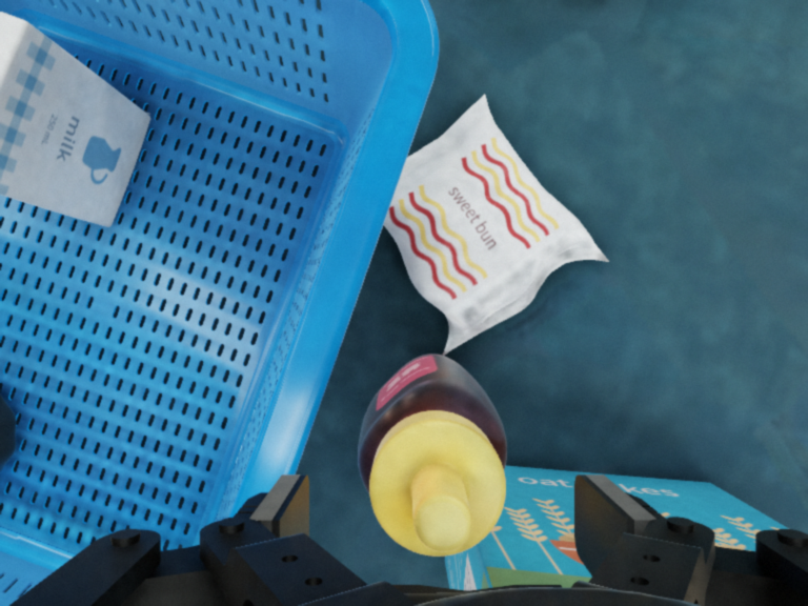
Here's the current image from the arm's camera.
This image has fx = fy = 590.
Question: State the up/down offset of the blue basket at (263, 426) from the gripper's pointing line in the tool frame.
Answer: 1.2 centimetres up.

Question: State the up/down offset of the white snack bag at (453, 198) from the gripper's pointing line in the tool frame.
Answer: 10.9 centimetres up.

Question: State the up/down offset of the spot at pixel (21, 7) from the gripper's pointing line in the tool frame.
Answer: 21.3 centimetres up.

Question: State the up/down offset of the spot at pixel (239, 35) from the gripper's pointing line in the tool frame.
Answer: 18.1 centimetres up.

Question: How close are the fingertips to the spot at pixel (682, 503), distance-wise?
Answer: 17.0 centimetres.

Question: Need the left-right offset of the blue basket at (263, 426) wrt the fingertips.
Answer: 6.2 centimetres to the left.

Question: lateral offset of the white snack bag at (453, 198) from the end effector's fingertips.
Answer: 1.4 centimetres to the right.

Question: Relative to my gripper, is the spot at pixel (21, 7) on the left or the right?
Answer: Left.

